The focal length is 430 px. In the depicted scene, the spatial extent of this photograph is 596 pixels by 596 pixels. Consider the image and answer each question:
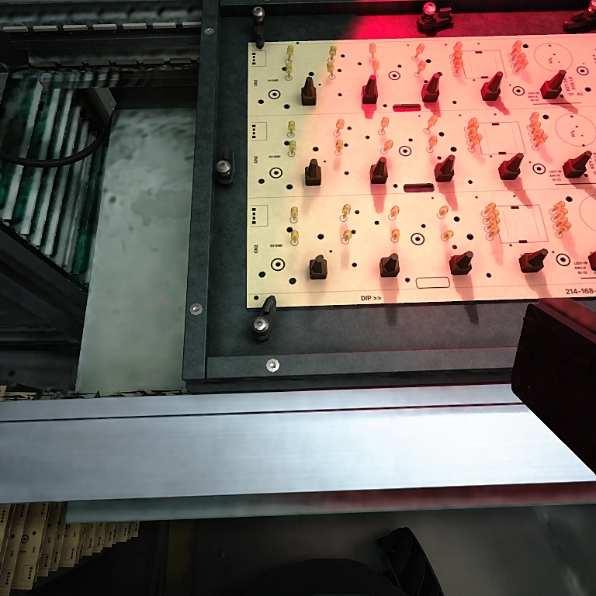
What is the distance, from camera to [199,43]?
28.6cm

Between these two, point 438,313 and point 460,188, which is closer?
point 438,313

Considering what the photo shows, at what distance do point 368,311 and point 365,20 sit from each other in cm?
18.8

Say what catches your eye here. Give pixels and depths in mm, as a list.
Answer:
- metal conveyor rails (391, 442): 183 mm
- cream circuit board (528, 266): 204 mm

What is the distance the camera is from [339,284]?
8.16 inches

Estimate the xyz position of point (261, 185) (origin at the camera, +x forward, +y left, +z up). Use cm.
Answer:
(22.6, 1.9, 5.9)

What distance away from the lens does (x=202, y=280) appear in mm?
200

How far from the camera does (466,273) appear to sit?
0.680 feet

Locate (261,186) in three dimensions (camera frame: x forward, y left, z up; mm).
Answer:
(226, 19, 58)

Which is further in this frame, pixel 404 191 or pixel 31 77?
pixel 31 77

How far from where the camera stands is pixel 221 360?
18.7 cm

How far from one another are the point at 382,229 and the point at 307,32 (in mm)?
140

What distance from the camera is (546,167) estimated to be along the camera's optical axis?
230mm

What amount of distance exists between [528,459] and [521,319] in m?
0.061

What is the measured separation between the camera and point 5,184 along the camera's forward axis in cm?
47.3

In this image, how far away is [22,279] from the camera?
1.912 ft

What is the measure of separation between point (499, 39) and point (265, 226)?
0.613 feet

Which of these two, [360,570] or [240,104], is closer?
[240,104]
